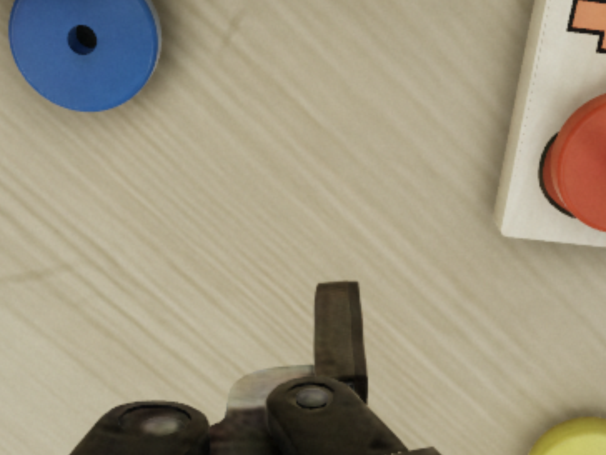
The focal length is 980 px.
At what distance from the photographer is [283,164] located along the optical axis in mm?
274

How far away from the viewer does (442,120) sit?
10.63 inches

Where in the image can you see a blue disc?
[104,65]

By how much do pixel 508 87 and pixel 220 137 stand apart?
8.0 centimetres

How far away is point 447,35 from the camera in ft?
0.860

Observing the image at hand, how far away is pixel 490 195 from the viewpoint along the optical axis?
0.277 metres

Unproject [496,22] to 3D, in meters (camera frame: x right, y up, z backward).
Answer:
(0.051, 0.054, -0.261)

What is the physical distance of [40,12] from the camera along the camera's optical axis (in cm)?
24.9

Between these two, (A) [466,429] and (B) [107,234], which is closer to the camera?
(B) [107,234]

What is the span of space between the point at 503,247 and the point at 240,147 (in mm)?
81

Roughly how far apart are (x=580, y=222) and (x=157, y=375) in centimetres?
13.2

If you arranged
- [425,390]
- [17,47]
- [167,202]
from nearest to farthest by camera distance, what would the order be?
[17,47]
[167,202]
[425,390]

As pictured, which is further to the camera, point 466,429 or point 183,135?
point 466,429

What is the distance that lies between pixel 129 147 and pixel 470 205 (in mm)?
97

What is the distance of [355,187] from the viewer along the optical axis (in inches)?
10.88

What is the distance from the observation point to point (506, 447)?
0.306 metres

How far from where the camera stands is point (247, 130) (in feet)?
0.889

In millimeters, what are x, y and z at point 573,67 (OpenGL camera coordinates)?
(69, 41, -252)
